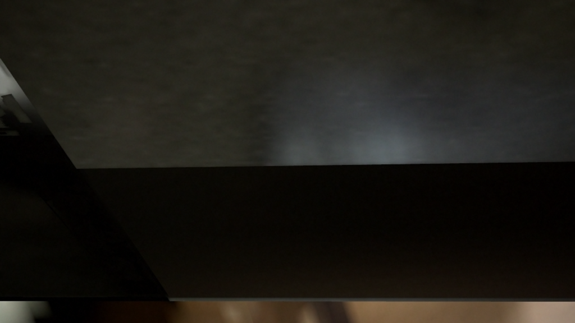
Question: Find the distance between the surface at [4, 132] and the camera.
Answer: Roughly 108.7 cm.

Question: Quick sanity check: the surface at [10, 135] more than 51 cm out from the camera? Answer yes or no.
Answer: Yes.

